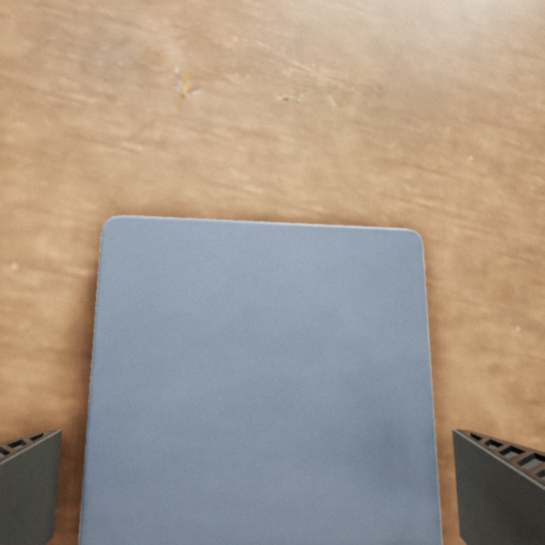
<question>Depth of the spot at (467, 95) from the viewer? No need to be exact.</question>
<answer>around 14 centimeters</answer>
<question>How far from the camera would you say the spot at (192, 411) is? No need to be exact.</question>
<answer>around 9 centimeters</answer>
<question>What's the camera depth reading for the spot at (543, 104)? No need to be exact.</question>
<answer>around 15 centimeters</answer>
<question>What's the camera's distance to the spot at (94, 192)? No need to be exact.</question>
<answer>around 11 centimeters</answer>
<question>Which of these two is further from the camera: the spot at (380, 292), the spot at (503, 256)?</question>
<answer>the spot at (503, 256)</answer>
<question>Any idea how far the spot at (120, 537) is from the spot at (503, 256)? No need to be exact.</question>
<answer>around 16 centimeters</answer>
<question>I want to know how far the spot at (543, 104) is from the spot at (467, 95). No need to be exact.</question>
<answer>around 4 centimeters</answer>
<question>In this picture, how far from the camera is the spot at (120, 537)? No need to be exact.</question>
<answer>around 8 centimeters</answer>
